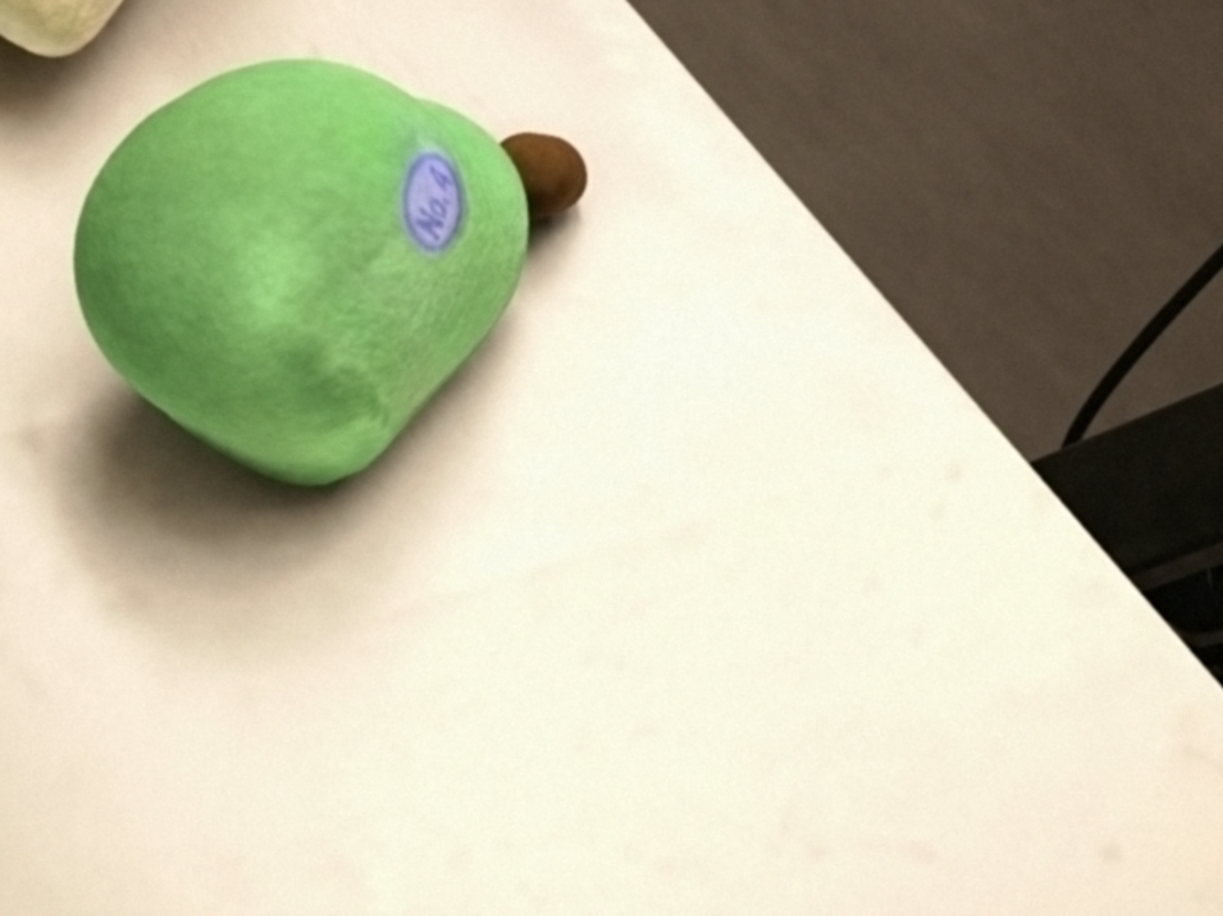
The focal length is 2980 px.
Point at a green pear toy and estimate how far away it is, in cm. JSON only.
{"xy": [255, 241], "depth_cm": 41.5}
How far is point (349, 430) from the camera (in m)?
0.431
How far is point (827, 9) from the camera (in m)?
1.861
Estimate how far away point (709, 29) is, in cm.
183.6
